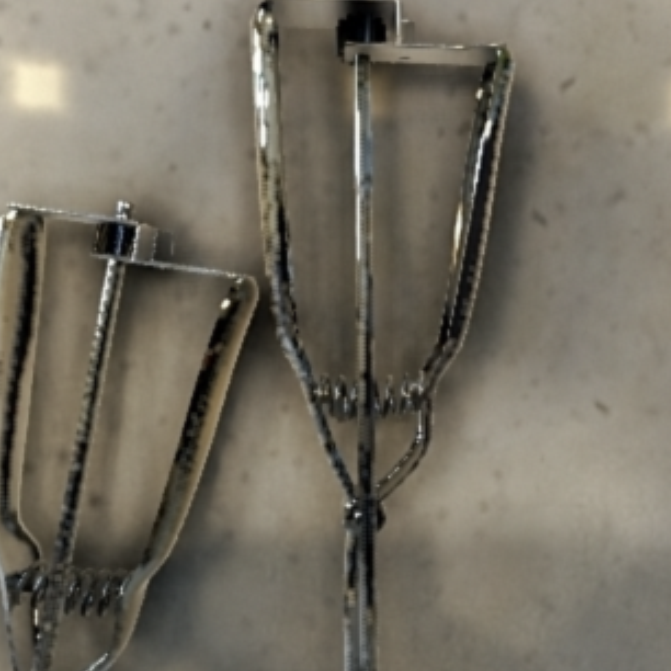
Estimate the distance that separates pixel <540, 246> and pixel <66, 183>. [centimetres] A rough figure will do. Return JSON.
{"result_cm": 12}

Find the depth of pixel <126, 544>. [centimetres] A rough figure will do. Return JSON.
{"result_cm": 15}

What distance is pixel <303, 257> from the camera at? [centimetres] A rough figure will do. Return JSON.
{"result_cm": 14}

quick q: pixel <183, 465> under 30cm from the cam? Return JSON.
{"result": true}

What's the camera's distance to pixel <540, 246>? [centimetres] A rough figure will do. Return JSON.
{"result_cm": 13}

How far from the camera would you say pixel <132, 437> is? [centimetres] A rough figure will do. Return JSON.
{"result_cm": 15}

